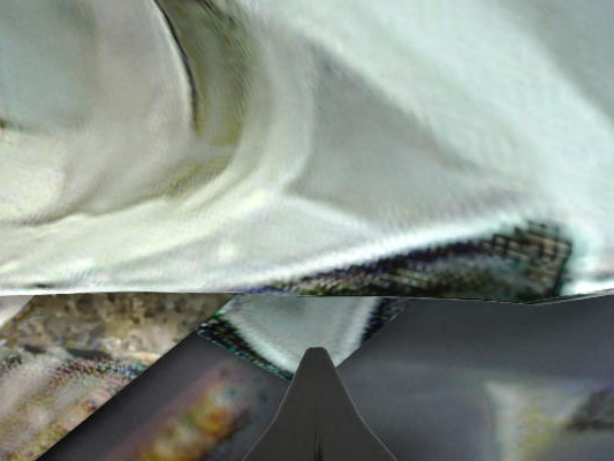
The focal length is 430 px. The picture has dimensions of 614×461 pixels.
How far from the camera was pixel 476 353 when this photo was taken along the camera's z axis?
136mm

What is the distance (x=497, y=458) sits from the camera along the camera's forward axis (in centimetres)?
14.1

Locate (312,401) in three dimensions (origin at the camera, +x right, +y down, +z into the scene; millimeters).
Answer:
(1, 31, 79)

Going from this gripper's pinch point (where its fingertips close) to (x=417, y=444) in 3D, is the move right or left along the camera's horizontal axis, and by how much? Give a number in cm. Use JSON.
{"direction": "right", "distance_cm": 3.4}

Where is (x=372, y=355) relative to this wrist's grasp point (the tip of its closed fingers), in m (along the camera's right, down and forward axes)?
(0.018, 0.005, 0.027)

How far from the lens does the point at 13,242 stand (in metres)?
0.102

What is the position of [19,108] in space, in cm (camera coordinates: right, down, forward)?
(-7.0, -2.9, 10.7)

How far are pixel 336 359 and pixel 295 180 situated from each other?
0.224 ft

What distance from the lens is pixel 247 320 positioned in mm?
124

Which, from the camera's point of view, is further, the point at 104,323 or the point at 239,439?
the point at 239,439

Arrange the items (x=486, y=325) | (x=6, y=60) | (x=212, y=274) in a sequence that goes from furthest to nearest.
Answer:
1. (x=486, y=325)
2. (x=6, y=60)
3. (x=212, y=274)

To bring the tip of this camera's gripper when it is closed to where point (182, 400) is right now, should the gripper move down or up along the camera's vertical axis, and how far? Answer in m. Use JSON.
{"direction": "down", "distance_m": 0.019}

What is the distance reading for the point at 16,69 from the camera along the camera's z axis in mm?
105

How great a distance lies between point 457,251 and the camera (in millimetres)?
63

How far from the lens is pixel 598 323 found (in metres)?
0.135

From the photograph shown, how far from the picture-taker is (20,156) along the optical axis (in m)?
0.108

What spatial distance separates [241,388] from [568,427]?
107 millimetres

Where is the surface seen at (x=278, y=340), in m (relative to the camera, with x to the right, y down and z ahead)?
(-0.008, 0.032, 0.125)

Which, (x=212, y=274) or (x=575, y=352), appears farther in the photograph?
(x=575, y=352)

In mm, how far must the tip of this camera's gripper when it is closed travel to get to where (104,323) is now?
58

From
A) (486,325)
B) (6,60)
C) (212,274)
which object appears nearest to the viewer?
(212,274)

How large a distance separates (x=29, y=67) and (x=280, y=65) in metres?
0.073

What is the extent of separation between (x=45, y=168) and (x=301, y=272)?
0.246 feet

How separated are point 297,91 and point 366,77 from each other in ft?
0.044

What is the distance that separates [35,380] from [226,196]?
0.270ft

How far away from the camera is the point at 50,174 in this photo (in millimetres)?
109

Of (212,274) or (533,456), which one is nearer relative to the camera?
(212,274)
